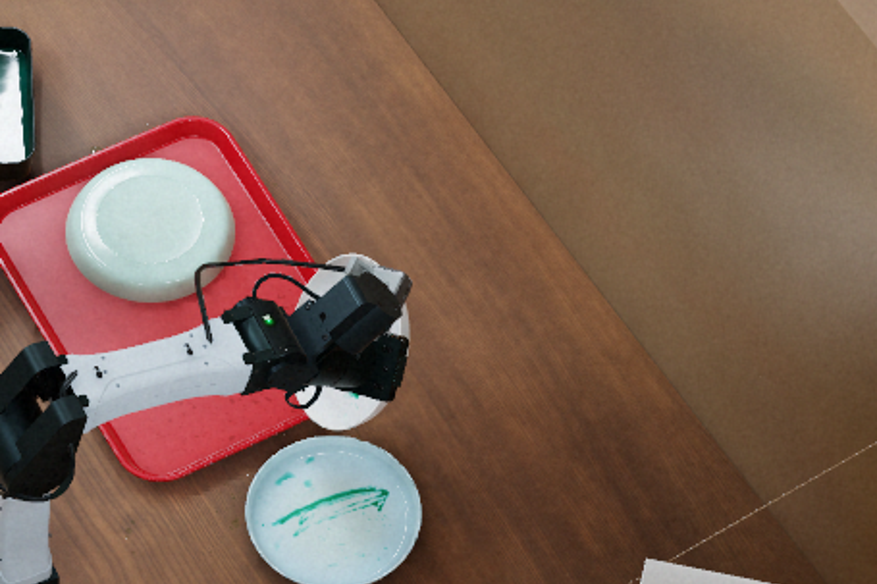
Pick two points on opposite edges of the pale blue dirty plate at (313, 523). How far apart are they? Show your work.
Physical span ≈ 18.6 cm
Opposite edges: (245, 513), (422, 513)
Apparent span = 422 - 245 = 177 px
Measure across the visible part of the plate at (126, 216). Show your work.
Physical span ≈ 17.6 cm
Opposite edges: (92, 283), (204, 177)
Apparent span = √((204 - 92)² + (283 - 177)²) = 154 px
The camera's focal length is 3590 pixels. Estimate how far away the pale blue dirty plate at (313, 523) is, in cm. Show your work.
Depth = focal length · physical span / apparent span = 3590 · 18.6 / 177 = 377.3 cm
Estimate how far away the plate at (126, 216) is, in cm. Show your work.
Depth = focal length · physical span / apparent span = 3590 · 17.6 / 154 = 410.3 cm
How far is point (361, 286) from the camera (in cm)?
345.3
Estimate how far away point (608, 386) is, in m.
3.938
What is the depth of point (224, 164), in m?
4.011
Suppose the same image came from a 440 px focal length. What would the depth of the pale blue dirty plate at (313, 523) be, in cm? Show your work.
Depth = focal length · physical span / apparent span = 440 · 18.6 / 177 = 46.2 cm
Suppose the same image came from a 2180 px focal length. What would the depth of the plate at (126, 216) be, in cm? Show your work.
Depth = focal length · physical span / apparent span = 2180 · 17.6 / 154 = 249.1 cm
